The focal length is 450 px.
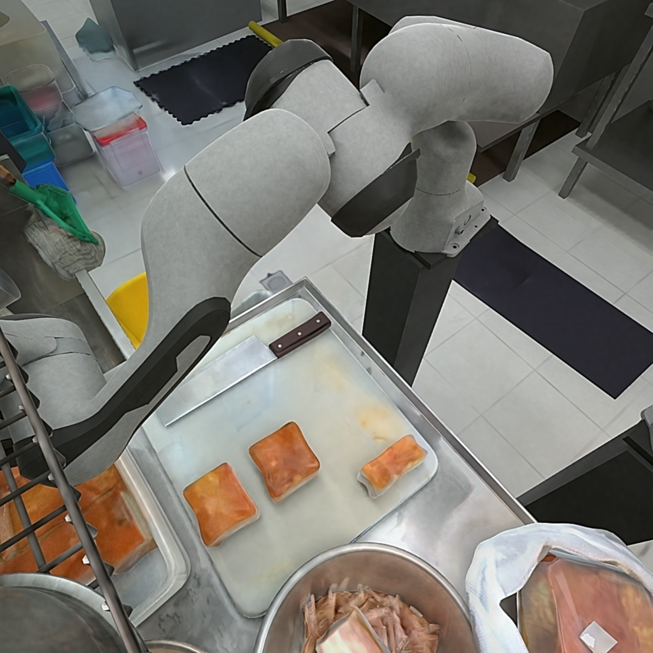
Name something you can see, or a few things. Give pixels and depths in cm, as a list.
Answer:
- steel cleaver [224, 370]: 74.9 cm
- white plastic bag [501, 562]: 53.8 cm
- mop [52, 246]: 110.6 cm
- orange pork block [298, 464]: 61.8 cm

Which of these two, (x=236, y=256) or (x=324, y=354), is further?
(x=324, y=354)

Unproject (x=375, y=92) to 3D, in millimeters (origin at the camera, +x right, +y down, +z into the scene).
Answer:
(50, -240, 462)

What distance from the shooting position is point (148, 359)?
40.5 cm

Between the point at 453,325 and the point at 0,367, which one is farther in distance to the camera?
the point at 453,325

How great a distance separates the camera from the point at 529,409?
1634mm

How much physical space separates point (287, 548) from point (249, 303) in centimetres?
85.1

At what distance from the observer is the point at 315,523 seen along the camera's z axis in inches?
24.76

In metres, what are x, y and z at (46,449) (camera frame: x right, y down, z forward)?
(-0.156, 0.068, 0.251)

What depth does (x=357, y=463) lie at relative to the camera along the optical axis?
2.210 feet

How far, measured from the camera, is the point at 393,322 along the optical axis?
113.9 cm

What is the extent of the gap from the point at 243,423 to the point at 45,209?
2.534ft

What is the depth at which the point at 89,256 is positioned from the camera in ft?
3.635

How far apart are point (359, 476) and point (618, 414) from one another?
4.641 ft

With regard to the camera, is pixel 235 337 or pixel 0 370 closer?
pixel 0 370

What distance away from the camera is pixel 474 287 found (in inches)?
75.59

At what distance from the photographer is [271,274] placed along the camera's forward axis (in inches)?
78.10

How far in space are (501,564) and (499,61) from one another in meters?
0.626
